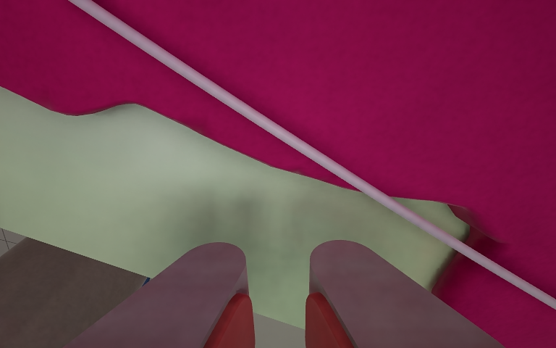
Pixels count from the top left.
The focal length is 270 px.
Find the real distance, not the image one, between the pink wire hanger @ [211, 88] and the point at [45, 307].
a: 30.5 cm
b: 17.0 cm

a

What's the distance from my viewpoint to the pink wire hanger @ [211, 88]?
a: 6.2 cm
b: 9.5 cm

b

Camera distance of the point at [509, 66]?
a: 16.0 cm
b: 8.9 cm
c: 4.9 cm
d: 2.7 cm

b

